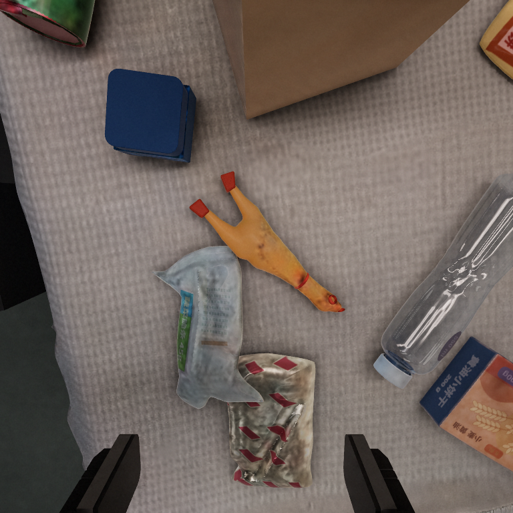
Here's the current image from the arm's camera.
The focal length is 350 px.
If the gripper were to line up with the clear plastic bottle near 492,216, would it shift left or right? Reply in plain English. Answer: I'm going with right.
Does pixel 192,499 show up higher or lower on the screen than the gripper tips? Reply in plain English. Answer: In the picture, pixel 192,499 appears lower than the gripper tips.
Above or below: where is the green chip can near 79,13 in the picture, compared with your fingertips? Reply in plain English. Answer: In the picture, the green chip can near 79,13 is above the fingertips.
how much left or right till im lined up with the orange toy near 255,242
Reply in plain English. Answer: My estimate is 5 mm right.
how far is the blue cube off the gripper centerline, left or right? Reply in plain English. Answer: For the blue cube: 80 mm left.
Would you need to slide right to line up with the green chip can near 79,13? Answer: no
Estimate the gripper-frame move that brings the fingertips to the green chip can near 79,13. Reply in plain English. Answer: It's 143 mm left, 258 mm up and 190 mm forward.
